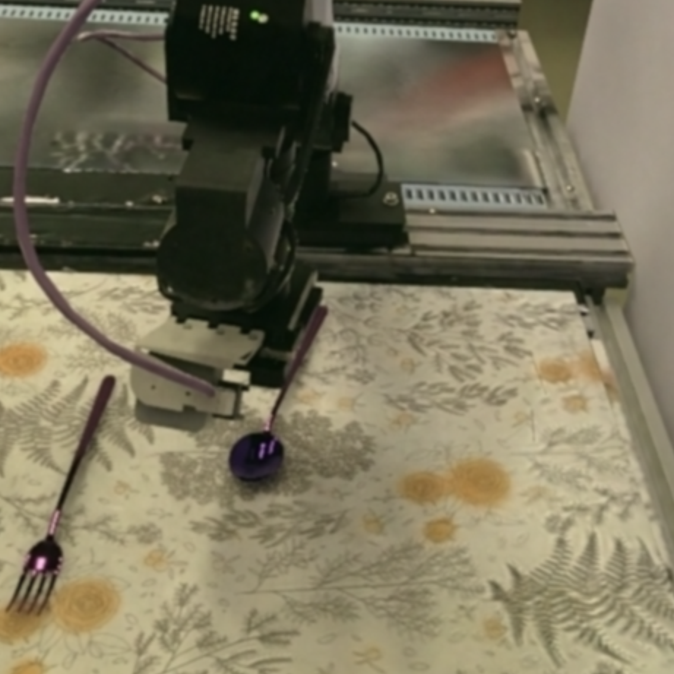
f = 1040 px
[request] In three-dimensional space, how far apart are the dark purple spoon near (255, 465) and the dark purple fork near (48, 550)?
A: 32.8 cm
B: 7.0 cm
C: 71.0 cm
D: 15.2 cm
[reply] D
[request] In three-dimensional space, how far apart are the spot at pixel (629, 180) and the spot at pixel (199, 149)?
A: 31.1 cm
B: 16.9 cm
C: 57.3 cm
[reply] C
[request] In three-dimensional space, how far apart are the spot at pixel (272, 303) and the spot at pixel (262, 195)?
A: 1.3 cm
B: 5.2 cm
C: 2.5 cm
D: 10.5 cm
[reply] D
[request] In three-dimensional space, how far apart are the spot at pixel (497, 351) and the spot at pixel (167, 529)?
A: 16.7 cm
B: 4.7 cm
C: 31.3 cm
D: 8.9 cm
[reply] C
[request] Which is further into the scene, the spot at pixel (262, 195) or the spot at pixel (167, 529)?
A: the spot at pixel (167, 529)
B: the spot at pixel (262, 195)
[reply] A
[request] The dark purple spoon near (255, 465): more than 100 cm from the lens or not?
A: Yes
B: No
[reply] B
[request] What's the extra depth of the spot at pixel (272, 303) beyond the spot at pixel (199, 149)?
A: 10.2 cm
B: 6.5 cm
[reply] A
